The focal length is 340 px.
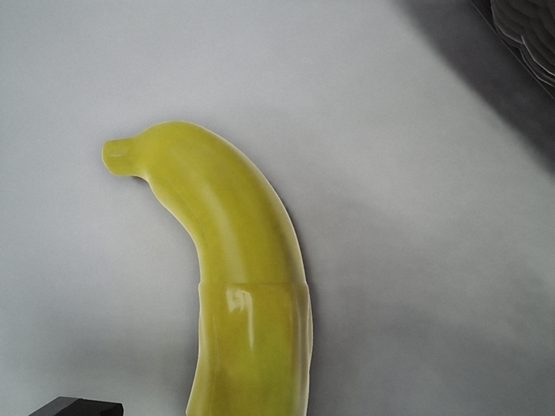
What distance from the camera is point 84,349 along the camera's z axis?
12.9 centimetres

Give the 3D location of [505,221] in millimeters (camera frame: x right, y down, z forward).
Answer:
(87, 5, 131)

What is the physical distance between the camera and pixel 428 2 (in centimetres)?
14.3

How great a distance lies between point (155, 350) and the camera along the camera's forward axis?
0.128m

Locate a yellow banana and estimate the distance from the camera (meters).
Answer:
[183,174], 0.102 meters

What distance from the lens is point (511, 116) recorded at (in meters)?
0.136

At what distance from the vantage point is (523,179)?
13.3 centimetres

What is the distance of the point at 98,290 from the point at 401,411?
0.396ft

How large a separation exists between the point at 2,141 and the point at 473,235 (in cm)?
19.0

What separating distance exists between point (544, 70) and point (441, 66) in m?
0.035

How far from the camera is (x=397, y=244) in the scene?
13.1cm

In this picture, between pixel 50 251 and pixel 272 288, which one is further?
pixel 50 251

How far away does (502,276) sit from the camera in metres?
0.128

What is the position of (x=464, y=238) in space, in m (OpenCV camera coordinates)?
(0.071, 0.011, 0.130)

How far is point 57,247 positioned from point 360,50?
14.4 cm

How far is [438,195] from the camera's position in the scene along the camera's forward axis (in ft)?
0.435

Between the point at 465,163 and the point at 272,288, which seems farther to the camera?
the point at 465,163
